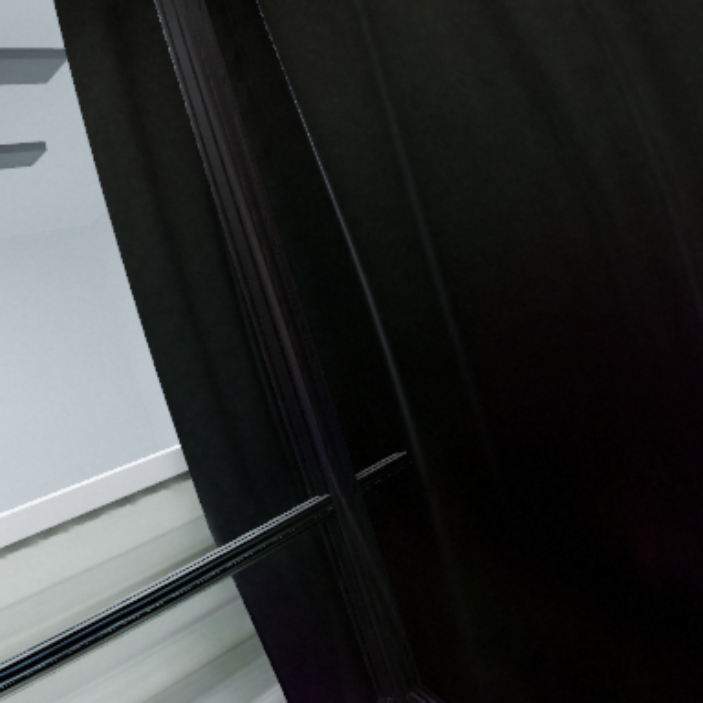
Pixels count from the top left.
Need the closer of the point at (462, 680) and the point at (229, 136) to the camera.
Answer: The point at (229, 136)
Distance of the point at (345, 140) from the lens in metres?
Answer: 1.42 metres
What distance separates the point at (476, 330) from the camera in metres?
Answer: 1.31 metres
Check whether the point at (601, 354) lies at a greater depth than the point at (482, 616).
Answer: Nope
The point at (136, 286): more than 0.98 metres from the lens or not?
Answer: Yep
